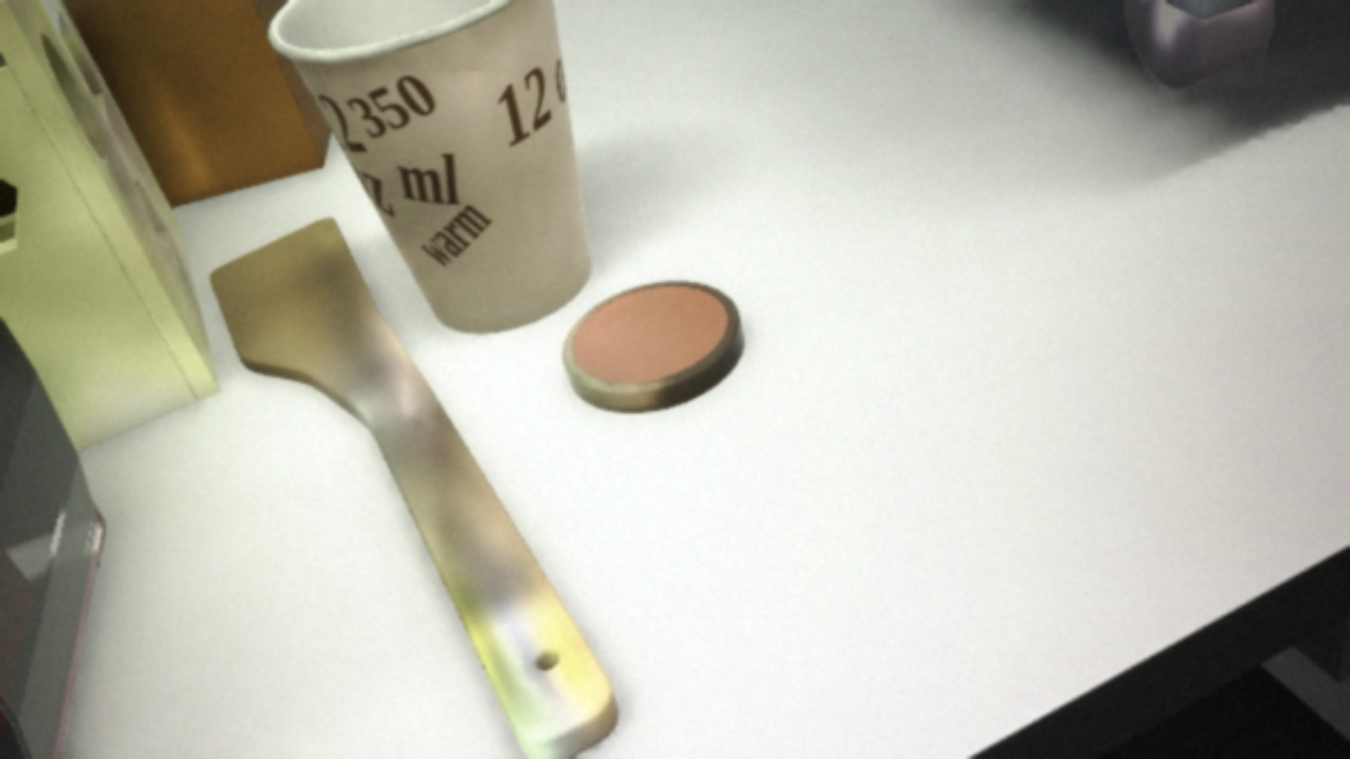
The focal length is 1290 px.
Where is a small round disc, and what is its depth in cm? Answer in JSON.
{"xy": [663, 344], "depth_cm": 39.4}
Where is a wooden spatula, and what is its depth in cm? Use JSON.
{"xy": [336, 321], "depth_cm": 45.3}
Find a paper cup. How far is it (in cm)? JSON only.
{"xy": [469, 79], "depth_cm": 37.3}
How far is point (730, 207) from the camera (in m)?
0.47
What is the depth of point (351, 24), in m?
0.43
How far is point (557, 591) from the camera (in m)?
0.33
